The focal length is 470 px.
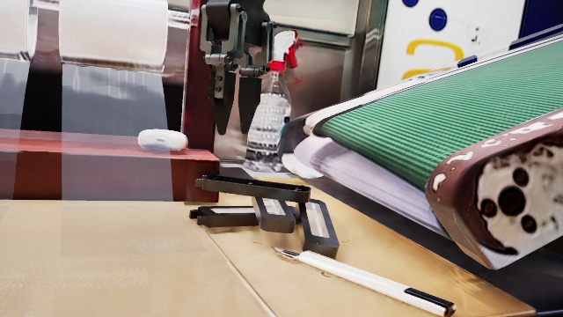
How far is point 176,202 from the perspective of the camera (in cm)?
51.8

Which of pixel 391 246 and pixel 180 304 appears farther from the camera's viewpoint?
pixel 391 246

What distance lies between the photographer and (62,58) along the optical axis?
1.711 feet

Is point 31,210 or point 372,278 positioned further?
point 31,210

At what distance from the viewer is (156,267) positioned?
0.34 meters

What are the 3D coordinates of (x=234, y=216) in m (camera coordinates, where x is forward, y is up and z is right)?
(0.457, -0.056, -0.046)

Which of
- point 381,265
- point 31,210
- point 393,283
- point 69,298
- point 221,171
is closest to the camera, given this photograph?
point 69,298

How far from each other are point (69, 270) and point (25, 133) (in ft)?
1.05

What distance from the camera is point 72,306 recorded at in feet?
0.91

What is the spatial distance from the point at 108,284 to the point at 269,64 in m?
0.53

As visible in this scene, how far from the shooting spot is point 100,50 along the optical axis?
0.52 metres

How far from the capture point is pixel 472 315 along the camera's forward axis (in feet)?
1.09

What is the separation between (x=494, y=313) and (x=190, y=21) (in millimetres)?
459

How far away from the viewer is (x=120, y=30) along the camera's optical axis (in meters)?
0.52

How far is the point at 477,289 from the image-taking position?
38.0 centimetres

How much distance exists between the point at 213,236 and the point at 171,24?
0.28m

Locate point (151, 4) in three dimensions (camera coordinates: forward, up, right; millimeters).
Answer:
(535, 174, -147)
